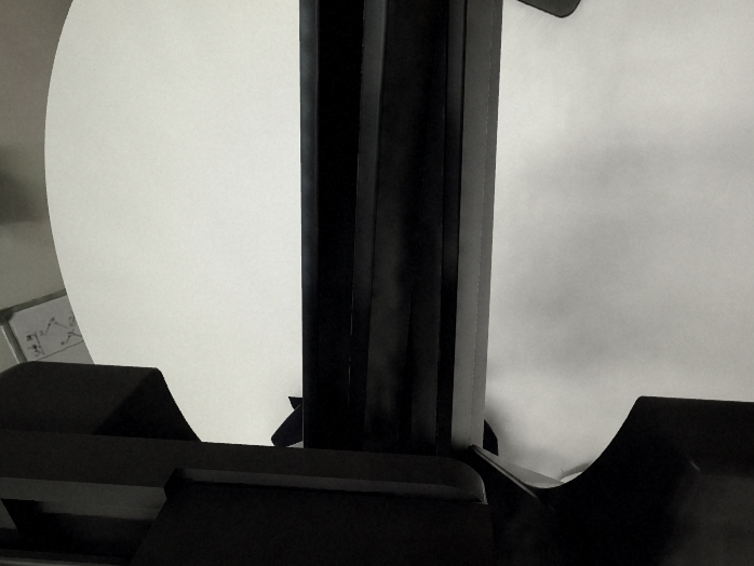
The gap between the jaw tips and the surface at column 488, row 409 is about twenty-four centimetres.
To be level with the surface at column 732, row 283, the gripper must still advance thirteen centimetres.
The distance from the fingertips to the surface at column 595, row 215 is twenty-two centimetres.
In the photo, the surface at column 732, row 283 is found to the right of the gripper.
